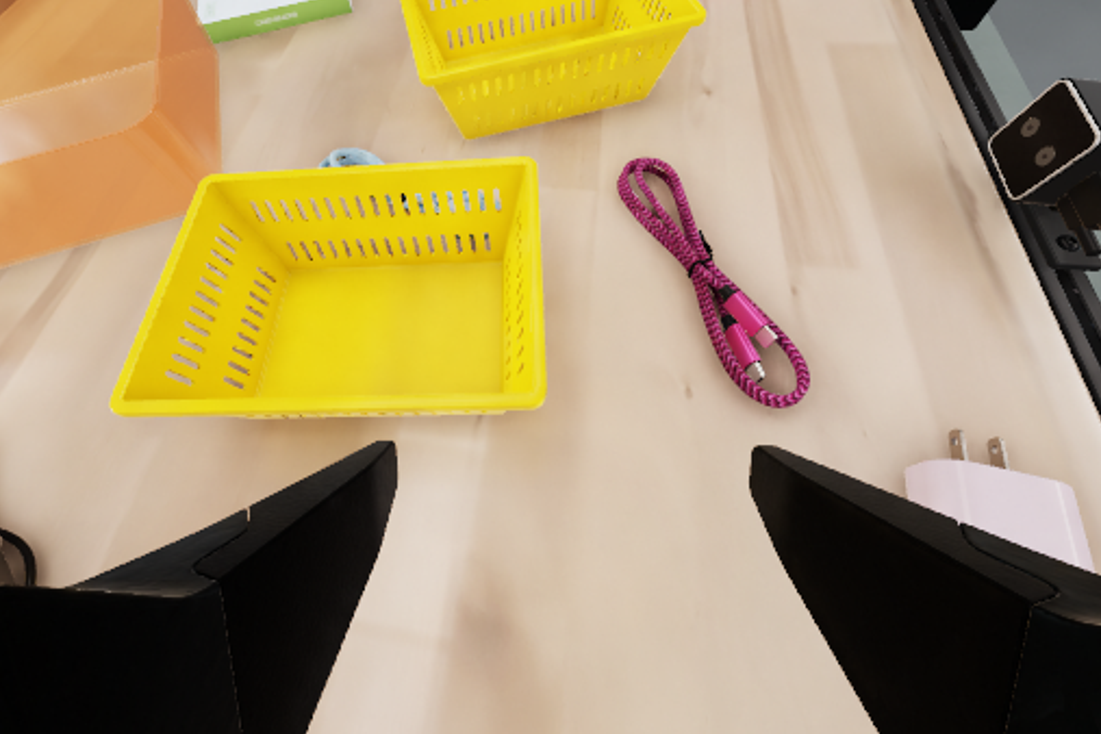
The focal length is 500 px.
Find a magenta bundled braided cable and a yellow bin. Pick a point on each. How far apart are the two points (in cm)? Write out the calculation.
Magenta bundled braided cable: pixel (706, 270), depth ≈ 23.4 cm
Yellow bin: pixel (611, 74), depth ≈ 28.4 cm
Difference across the image ≈ 11.8 cm
Depth difference = 28.4 − 23.4 = 5.0 cm
Distance = √(difference across the image² + depth difference²) = √(11.8² + 5.0²) = 12.8 cm
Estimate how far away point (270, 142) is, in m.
0.324
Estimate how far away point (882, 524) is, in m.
0.067
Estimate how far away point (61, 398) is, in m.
0.242
